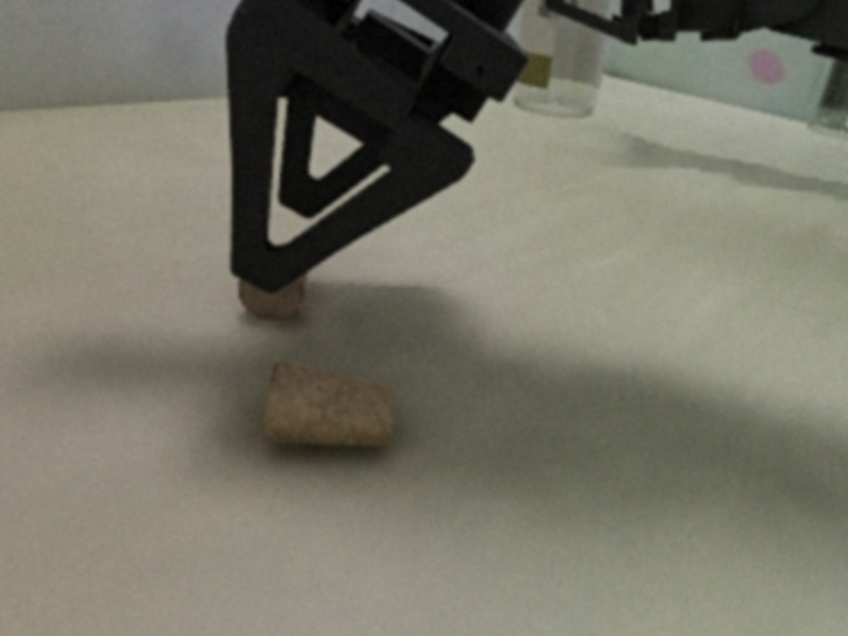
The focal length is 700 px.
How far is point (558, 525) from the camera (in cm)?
18.0
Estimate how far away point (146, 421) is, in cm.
19.2
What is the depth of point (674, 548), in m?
0.178
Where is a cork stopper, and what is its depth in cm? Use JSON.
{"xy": [342, 414], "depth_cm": 18.6}
